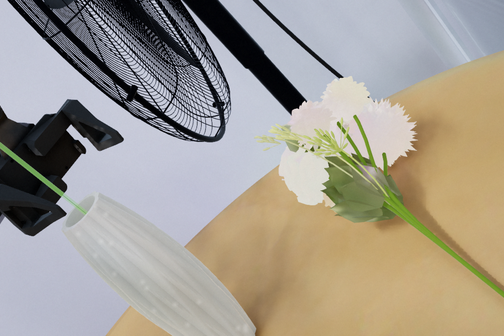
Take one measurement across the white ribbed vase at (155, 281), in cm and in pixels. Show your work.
Physical span ≈ 7.2 cm
Edge pixels: (133, 308), (184, 247)
Apparent span = √((184 − 133)² + (308 − 247)²) = 80 px
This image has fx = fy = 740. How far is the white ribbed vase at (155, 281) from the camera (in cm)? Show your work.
Distance from the camera = focal length × physical span ÷ apparent span = 740 × 7.2 ÷ 80 = 66.6 cm
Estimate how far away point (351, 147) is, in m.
0.764
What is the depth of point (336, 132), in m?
0.737
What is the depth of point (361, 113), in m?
0.746
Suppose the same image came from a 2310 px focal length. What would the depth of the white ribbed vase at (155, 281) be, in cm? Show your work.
Distance from the camera = focal length × physical span ÷ apparent span = 2310 × 7.2 ÷ 80 = 207.9 cm
